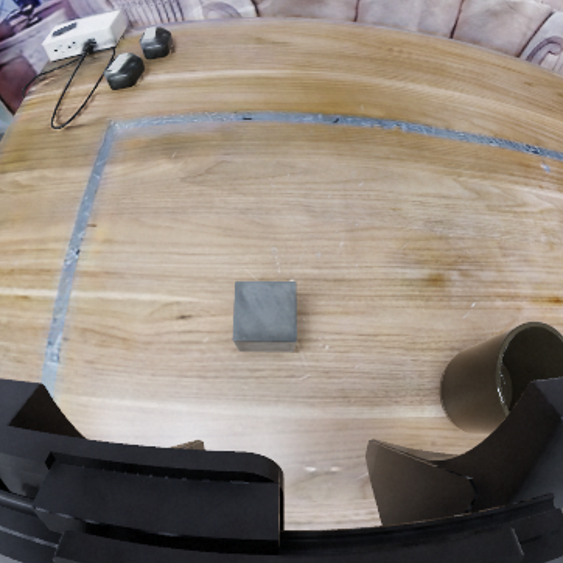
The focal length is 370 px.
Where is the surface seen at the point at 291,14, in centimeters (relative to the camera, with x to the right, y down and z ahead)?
(1.9, -47.3, 54.7)

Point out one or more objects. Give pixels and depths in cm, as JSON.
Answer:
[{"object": "grey cube", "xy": [262, 311], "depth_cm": 30.4}, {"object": "white box", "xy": [111, 31], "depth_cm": 48.7}]

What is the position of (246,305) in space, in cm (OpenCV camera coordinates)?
(-2.9, 2.0, 30.6)

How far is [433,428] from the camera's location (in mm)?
318

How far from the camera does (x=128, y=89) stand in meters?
0.475

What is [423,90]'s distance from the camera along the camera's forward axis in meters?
0.477

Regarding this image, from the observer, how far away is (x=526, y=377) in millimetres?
296

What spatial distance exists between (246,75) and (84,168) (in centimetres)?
25.7

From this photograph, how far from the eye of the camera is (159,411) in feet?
1.057

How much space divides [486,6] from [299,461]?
75.6 cm

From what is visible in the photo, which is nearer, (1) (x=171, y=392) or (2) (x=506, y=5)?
(1) (x=171, y=392)

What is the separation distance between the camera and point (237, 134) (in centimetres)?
43.7

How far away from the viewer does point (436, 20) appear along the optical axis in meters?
0.524

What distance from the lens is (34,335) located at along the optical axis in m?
0.345

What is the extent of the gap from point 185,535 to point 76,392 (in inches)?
14.33

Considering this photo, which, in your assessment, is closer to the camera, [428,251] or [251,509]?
[251,509]

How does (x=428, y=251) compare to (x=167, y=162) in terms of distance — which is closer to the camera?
(x=428, y=251)

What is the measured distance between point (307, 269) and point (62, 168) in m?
0.348
